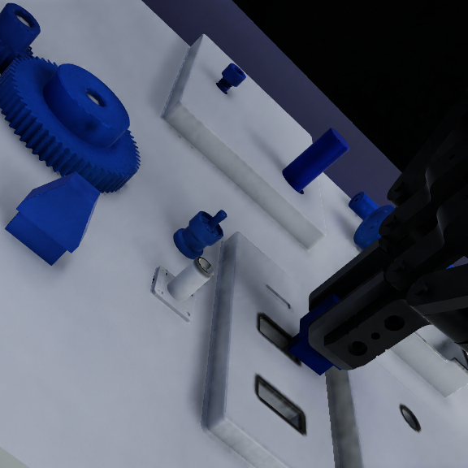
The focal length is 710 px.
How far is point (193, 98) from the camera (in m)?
0.371
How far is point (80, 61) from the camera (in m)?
0.334
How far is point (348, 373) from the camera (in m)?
0.291
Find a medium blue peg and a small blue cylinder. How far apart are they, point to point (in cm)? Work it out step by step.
Medium blue peg: pixel (329, 152), depth ≈ 38.0 cm
Small blue cylinder: pixel (235, 75), depth ≈ 41.2 cm
Difference across the image ≈ 6.7 cm
Depth difference = 41.2 − 38.0 = 3.2 cm
Straight-line distance = √(difference across the image² + depth difference²) = √(6.7² + 3.2²) = 7.4 cm
